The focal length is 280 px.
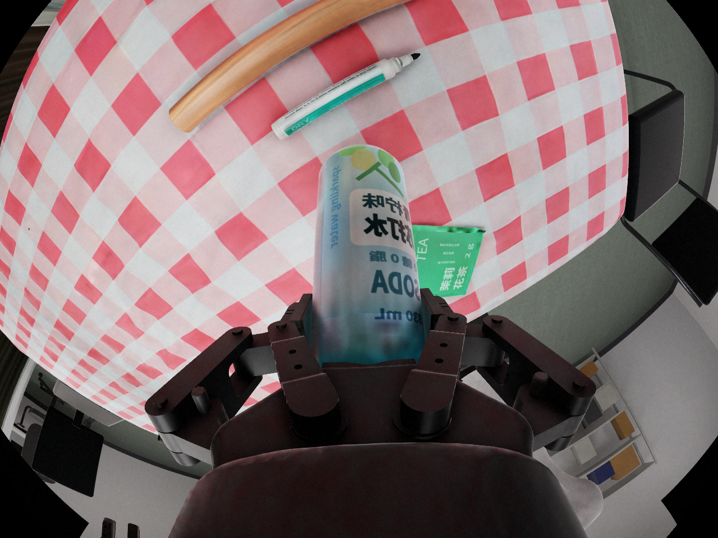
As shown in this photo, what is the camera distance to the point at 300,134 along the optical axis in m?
0.199

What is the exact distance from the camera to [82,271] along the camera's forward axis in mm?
233

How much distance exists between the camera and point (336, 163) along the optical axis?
155 mm

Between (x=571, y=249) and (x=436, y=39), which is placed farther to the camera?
(x=571, y=249)

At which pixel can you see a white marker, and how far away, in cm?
(317, 104), 17.7 cm

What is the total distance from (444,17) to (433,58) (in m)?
0.039

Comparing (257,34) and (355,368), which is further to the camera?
(257,34)

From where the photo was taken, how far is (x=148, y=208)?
21.2 cm

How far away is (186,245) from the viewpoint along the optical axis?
246 mm

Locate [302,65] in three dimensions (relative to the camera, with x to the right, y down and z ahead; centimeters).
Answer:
(-4.2, -15.1, 16.8)

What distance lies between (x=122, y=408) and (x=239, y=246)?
2.008 feet

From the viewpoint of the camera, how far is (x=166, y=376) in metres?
0.370

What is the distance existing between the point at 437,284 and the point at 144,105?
0.346 metres

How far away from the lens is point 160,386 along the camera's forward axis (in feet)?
1.287

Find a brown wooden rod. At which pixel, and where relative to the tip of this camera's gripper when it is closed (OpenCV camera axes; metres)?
(221, 89), offset (-0.098, -0.145, -0.006)

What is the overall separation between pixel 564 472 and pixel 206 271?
0.616 metres

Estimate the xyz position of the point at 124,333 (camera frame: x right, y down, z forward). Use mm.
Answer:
(-346, 95, 306)

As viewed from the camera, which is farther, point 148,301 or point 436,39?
point 148,301

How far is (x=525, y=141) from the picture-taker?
0.227 metres
